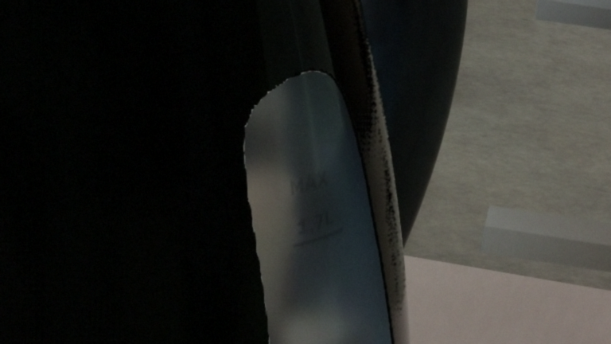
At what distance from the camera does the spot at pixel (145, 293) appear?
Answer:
The spot at pixel (145, 293) sits about 47.1 cm away.
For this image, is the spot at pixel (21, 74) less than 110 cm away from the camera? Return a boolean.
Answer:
True
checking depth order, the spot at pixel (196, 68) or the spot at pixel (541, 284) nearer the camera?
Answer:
The spot at pixel (196, 68), by the look of it.
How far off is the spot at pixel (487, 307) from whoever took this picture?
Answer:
Roughly 80.9 cm.
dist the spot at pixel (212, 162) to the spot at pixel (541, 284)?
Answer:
Just about 38.1 cm.
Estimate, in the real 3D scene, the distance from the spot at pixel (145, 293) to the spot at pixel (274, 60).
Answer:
roughly 5.4 cm
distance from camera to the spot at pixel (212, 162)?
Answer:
It's about 46.9 cm away.
